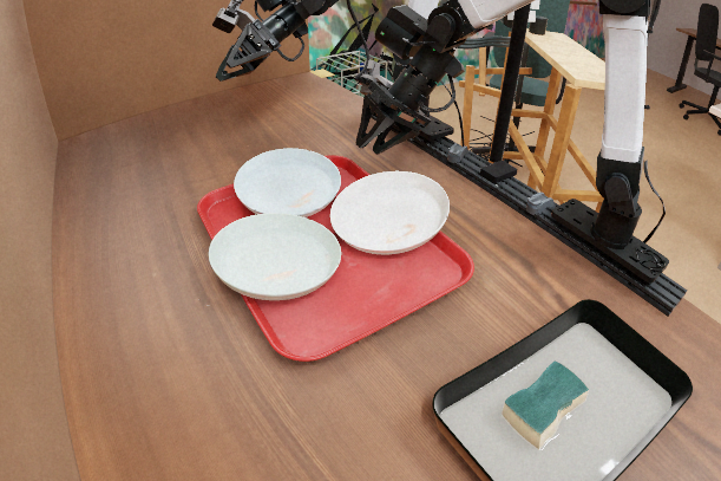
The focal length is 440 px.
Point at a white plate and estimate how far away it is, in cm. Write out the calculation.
Pixel: (401, 208)
Edges: (330, 212), (448, 212)
Apparent size = 448 − 330 = 118 px
True size ≈ 18.3 cm
Depth = focal length × true size / apparent size = 440 × 18.3 / 118 = 68.2 cm
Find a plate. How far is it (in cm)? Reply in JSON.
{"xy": [293, 171], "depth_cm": 77.2}
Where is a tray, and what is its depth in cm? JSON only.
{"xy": [585, 452], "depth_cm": 39.9}
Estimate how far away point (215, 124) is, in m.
0.970
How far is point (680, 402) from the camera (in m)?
0.421
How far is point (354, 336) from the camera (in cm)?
51.6
